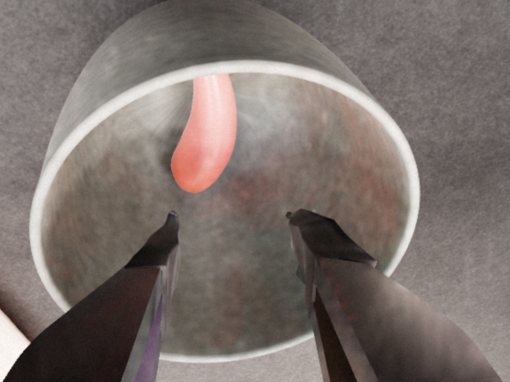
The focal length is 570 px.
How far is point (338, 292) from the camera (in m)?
0.117
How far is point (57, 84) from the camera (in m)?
0.225
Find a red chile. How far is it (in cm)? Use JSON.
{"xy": [200, 163], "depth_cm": 21.3}
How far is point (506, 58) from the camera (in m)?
0.247
